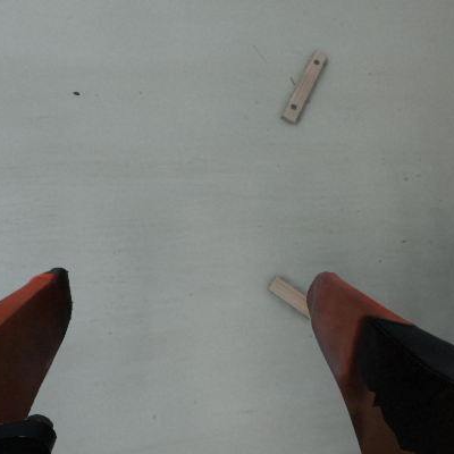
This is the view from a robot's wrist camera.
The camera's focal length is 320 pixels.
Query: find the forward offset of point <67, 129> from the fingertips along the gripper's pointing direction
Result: Approx. 10.1 inches.
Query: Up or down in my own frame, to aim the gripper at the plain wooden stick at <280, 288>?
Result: It's down in the gripper's frame.
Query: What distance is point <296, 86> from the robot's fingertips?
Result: It measures 14.1 inches.
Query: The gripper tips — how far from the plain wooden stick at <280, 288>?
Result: 9.3 inches away.
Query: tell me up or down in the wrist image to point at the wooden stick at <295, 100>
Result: That's a move up.
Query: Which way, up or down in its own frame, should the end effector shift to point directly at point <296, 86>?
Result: Shift up.
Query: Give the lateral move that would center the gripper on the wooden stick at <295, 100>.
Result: Just about 4.9 inches to the right.
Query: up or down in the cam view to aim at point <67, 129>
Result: Nudge it up.
